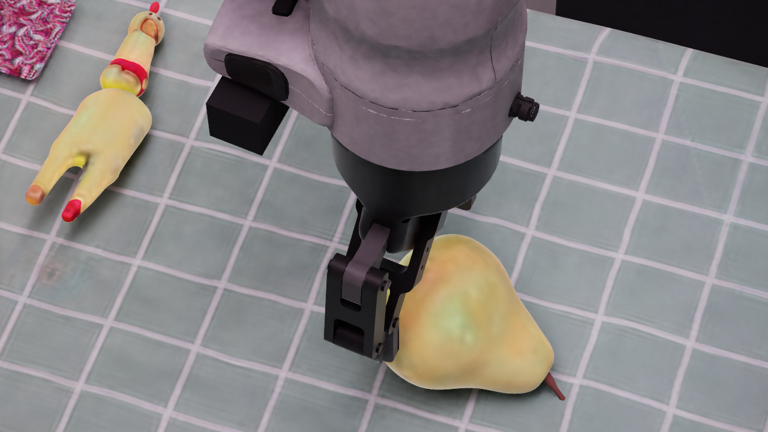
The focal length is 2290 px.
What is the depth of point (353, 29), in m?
0.87
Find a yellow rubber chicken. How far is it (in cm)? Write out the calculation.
Position in the image: (114, 131)
Edges: (85, 97), (145, 136)
Size in pixels = sqrt((145 - 85)**2 + (136 - 97)**2) = 72 px
Real size ~ 3.8 cm
Depth = focal length * real size / size in pixels = 2290 * 3.8 / 72 = 120.9 cm
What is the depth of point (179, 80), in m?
1.24
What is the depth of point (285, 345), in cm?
114.8
